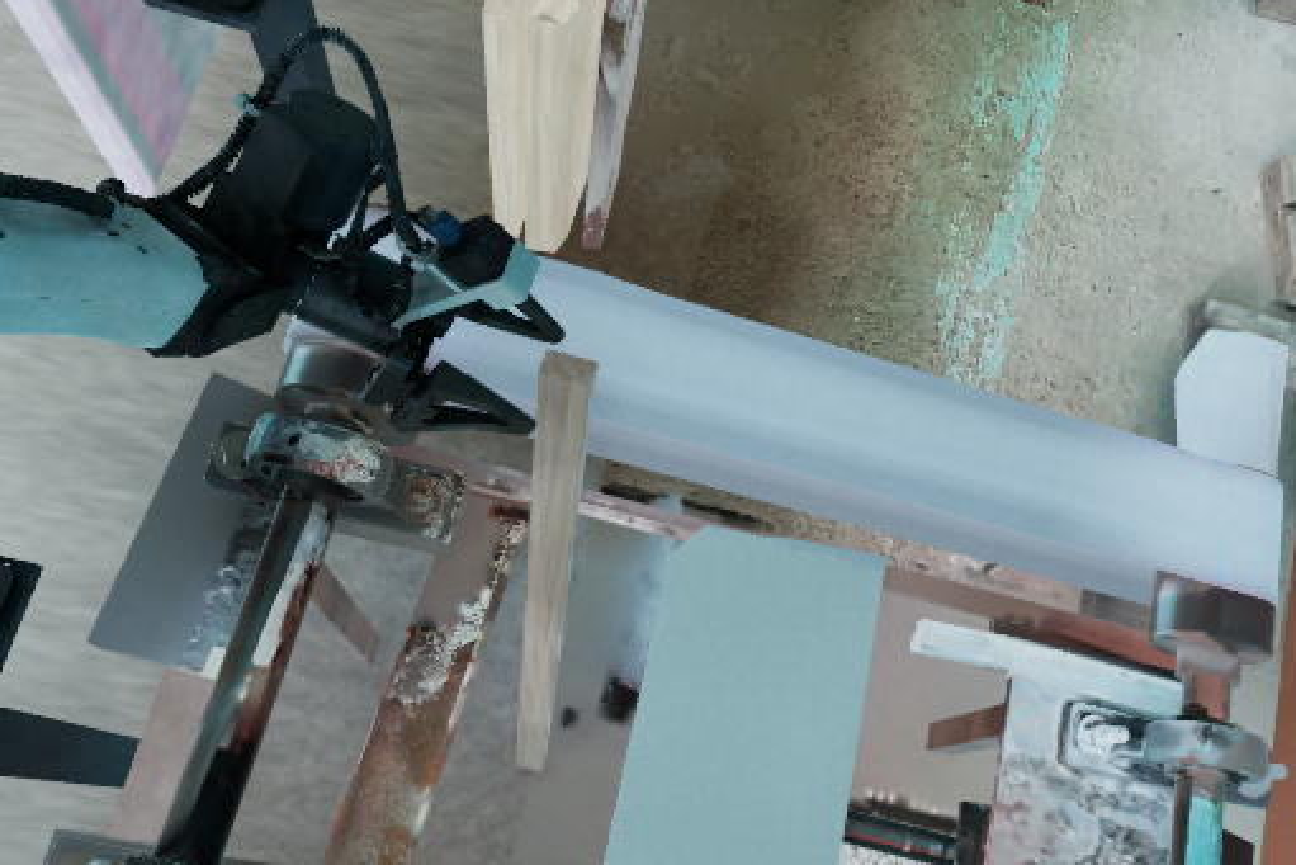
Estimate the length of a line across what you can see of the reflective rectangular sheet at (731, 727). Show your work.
True size ≈ 17.4 cm
Edges: (637, 712), (857, 748)
Apparent size = √((857 - 637)² + (748 - 712)²) = 223 px
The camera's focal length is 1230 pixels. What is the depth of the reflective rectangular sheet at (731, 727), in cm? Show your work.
Depth = focal length × true size / apparent size = 1230 × 17.4 / 223 = 96.0 cm
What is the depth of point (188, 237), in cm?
64.2
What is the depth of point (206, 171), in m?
0.680
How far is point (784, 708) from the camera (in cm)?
95.7
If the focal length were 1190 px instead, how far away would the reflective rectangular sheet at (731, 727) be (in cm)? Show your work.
Depth = focal length × true size / apparent size = 1190 × 17.4 / 223 = 92.9 cm
